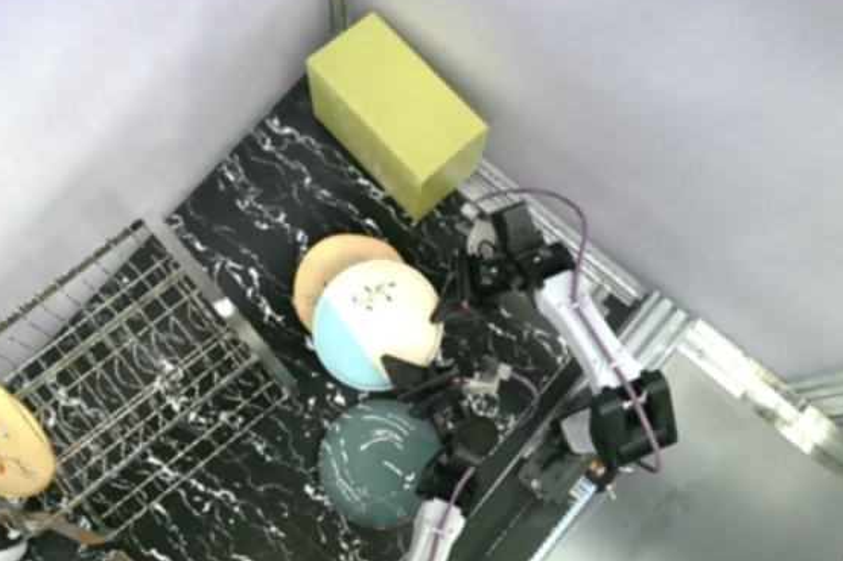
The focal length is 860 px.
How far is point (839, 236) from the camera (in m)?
1.055
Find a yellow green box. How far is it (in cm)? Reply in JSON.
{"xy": [391, 88], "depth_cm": 139.1}
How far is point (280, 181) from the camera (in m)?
1.554
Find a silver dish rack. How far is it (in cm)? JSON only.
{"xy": [238, 321], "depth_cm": 110.3}
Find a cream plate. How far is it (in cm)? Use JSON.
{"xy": [12, 452], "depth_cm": 108.8}
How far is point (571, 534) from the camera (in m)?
1.437
